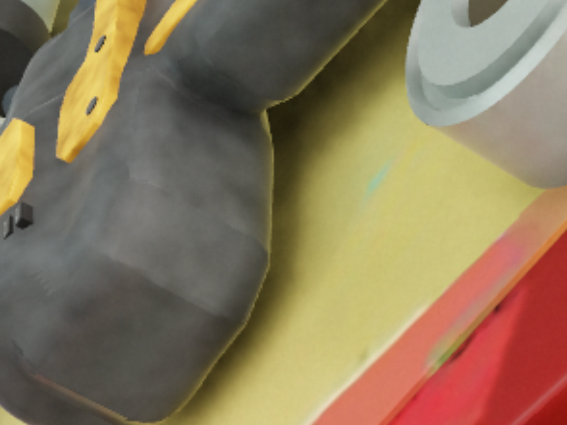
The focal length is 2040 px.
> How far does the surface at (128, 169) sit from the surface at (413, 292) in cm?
9
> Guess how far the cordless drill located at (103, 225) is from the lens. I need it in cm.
50
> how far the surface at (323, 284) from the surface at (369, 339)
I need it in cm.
4
